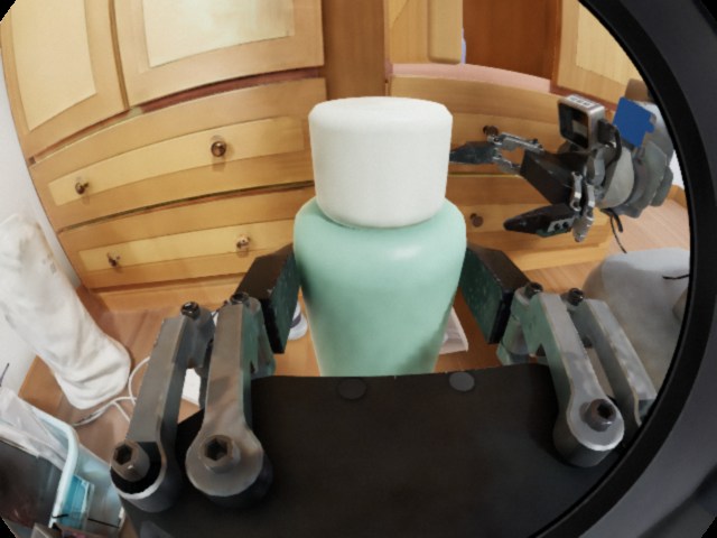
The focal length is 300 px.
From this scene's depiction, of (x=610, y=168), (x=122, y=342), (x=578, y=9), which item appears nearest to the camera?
(x=610, y=168)

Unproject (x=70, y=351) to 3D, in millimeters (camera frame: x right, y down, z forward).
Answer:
(-568, 162, 380)

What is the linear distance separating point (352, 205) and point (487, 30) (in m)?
1.241

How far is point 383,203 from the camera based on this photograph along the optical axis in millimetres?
78

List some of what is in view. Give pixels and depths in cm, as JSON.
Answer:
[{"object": "tall white column", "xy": [61, 344], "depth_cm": 35.8}, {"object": "green bottle", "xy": [396, 205], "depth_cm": 7.9}]

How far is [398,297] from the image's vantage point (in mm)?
86

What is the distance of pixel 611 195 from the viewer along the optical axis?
224mm

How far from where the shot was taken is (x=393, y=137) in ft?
0.220

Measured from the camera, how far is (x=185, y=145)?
0.459 meters

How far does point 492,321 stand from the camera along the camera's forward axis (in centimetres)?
8.4

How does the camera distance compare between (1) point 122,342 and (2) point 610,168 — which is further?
(1) point 122,342

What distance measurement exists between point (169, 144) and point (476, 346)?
2.460ft

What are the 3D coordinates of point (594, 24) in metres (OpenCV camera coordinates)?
(0.512, -0.531, 0.346)

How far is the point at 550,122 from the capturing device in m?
0.504

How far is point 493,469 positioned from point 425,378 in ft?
0.067

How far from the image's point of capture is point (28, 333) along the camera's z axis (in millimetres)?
308

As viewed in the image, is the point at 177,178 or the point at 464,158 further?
the point at 177,178

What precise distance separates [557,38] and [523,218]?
1.877ft
